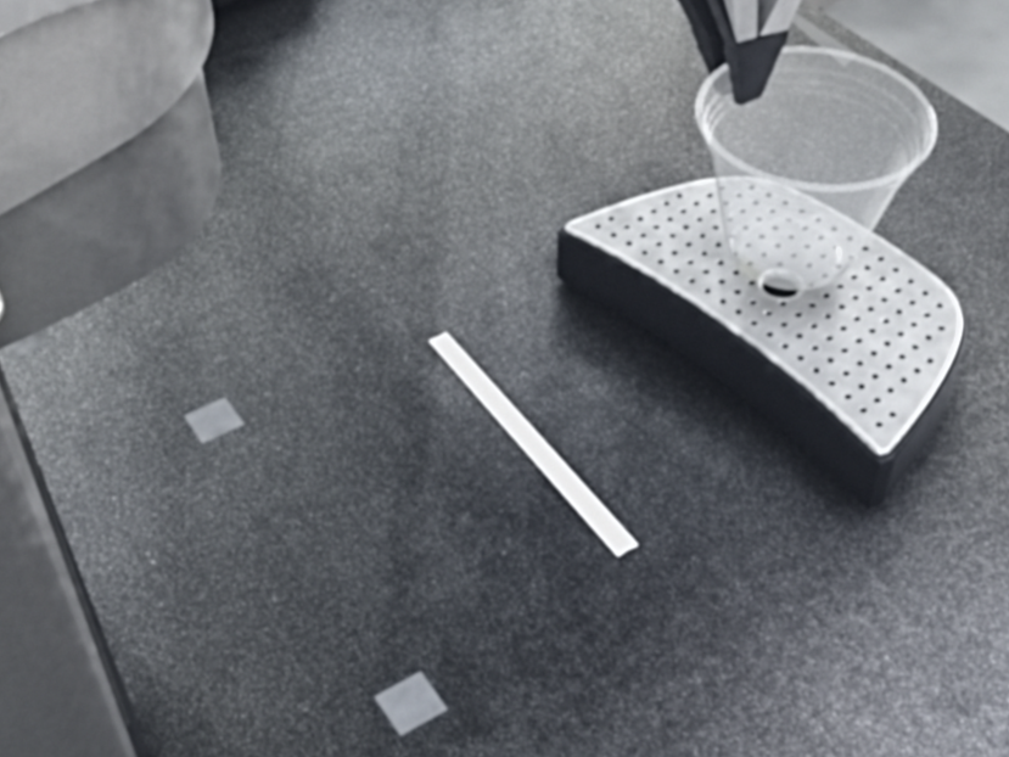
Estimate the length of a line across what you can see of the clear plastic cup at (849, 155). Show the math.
Actual span ≈ 8.9 cm
Edges: (716, 188), (935, 134)
Span in the image = √((935 - 716)² + (188 - 134)²) = 226 px
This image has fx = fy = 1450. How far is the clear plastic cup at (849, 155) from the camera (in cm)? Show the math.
Depth = focal length · actual span / span in the image = 1450 · 8.9 / 226 = 57.1 cm
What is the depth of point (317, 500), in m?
0.608
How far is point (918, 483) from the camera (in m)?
0.607
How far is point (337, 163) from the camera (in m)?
0.767
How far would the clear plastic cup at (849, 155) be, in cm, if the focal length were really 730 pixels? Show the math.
Depth = focal length · actual span / span in the image = 730 · 8.9 / 226 = 28.7 cm
